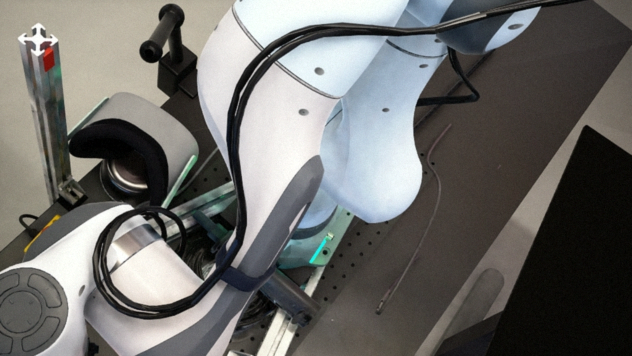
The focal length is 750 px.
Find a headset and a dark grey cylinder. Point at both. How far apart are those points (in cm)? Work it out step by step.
Headset: pixel (128, 118), depth ≈ 112.5 cm
Dark grey cylinder: pixel (284, 292), depth ≈ 113.2 cm
Offset in the image plane ≈ 35.0 cm
Depth offset = 113.2 - 112.5 = 0.7 cm
Distance = √(offset in the image plane² + depth offset²) = √(35.0² + 0.7²) = 35.0 cm
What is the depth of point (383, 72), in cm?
74.7
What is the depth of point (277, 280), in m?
1.138
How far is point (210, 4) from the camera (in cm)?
224.7
